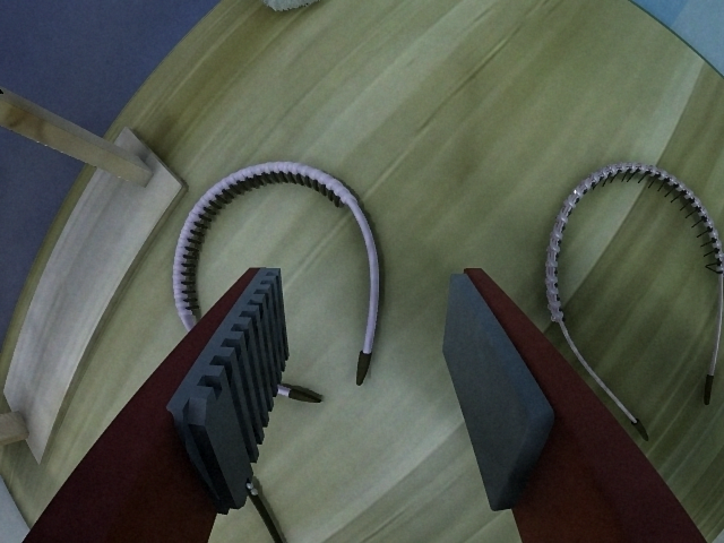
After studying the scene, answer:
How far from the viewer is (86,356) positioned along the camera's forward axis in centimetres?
23.5

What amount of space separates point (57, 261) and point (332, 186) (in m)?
0.264

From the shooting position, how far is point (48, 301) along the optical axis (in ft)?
0.806

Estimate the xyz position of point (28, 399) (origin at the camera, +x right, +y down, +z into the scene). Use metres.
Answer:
(-0.337, 0.130, 0.245)

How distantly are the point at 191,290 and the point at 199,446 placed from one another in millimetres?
202

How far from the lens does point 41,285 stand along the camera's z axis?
25.0 centimetres

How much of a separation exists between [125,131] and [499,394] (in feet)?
1.053

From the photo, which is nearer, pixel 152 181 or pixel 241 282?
pixel 241 282

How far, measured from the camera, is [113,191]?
0.237 m

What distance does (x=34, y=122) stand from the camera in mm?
128

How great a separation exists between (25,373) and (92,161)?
0.833 feet

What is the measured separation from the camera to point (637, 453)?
2.4cm

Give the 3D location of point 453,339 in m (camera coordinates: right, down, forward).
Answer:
(0.017, 0.013, 0.066)

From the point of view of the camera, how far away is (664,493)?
0.063 ft

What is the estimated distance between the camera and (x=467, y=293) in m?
0.060

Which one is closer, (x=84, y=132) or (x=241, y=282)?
(x=241, y=282)

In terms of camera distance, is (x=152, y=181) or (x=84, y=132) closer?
(x=84, y=132)
